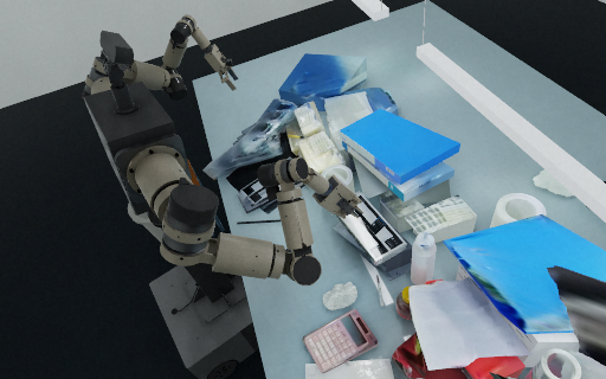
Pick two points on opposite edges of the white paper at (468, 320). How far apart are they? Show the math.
Physical size ≈ 19.7 cm
Opposite edges: (461, 279), (475, 358)
Size in the image = √((475 - 461)² + (358 - 279)²) = 80 px
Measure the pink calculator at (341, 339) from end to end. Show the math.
Physical size ≈ 17.5 cm
Opposite edges: (312, 356), (368, 326)
Size in the image = √((368 - 312)² + (356 - 326)²) = 64 px
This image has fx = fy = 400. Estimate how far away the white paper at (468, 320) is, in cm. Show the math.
Distance from the camera = focal length × physical size / size in the image = 400 × 19.7 / 80 = 98.5 cm
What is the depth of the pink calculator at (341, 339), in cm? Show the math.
Distance from the camera = focal length × physical size / size in the image = 400 × 17.5 / 64 = 109.4 cm
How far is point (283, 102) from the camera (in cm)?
168.5
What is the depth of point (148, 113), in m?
1.109
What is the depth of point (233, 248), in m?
0.959
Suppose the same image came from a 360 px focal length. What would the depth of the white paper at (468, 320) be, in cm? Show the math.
Distance from the camera = focal length × physical size / size in the image = 360 × 19.7 / 80 = 88.7 cm
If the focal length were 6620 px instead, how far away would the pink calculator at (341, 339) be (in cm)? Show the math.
Distance from the camera = focal length × physical size / size in the image = 6620 × 17.5 / 64 = 1810.2 cm
